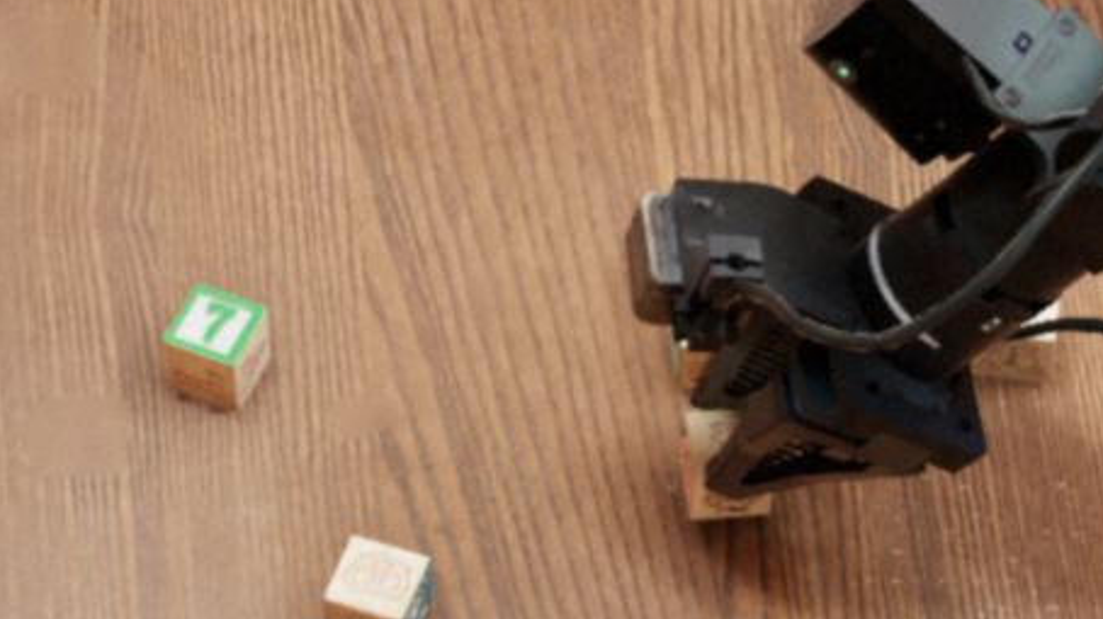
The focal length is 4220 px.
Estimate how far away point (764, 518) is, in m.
1.56
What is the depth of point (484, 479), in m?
1.57
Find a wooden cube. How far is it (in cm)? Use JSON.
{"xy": [389, 610], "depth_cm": 150.1}
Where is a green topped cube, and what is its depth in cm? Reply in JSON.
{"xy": [212, 360], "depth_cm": 156.6}
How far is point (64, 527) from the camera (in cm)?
155.6
